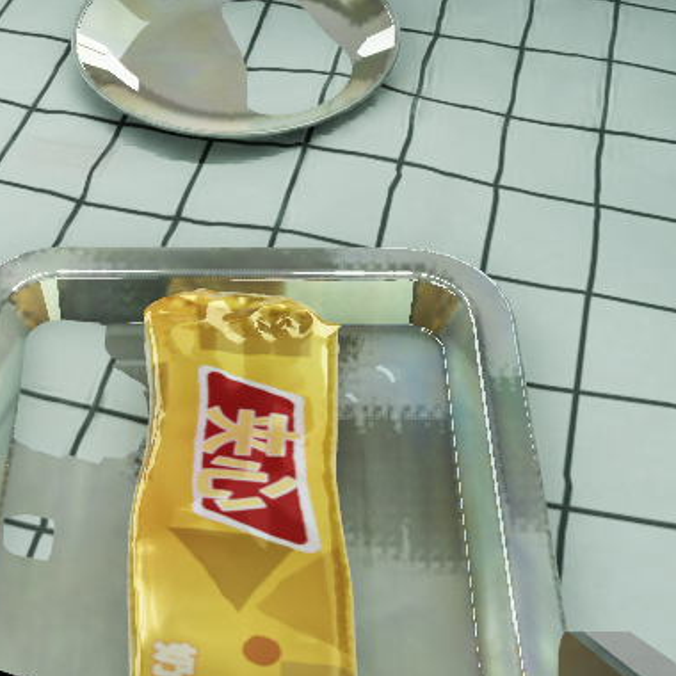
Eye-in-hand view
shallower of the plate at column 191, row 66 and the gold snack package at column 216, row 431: gold snack package
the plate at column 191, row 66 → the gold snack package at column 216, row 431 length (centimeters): 22
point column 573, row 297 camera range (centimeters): 41
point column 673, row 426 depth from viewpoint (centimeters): 38
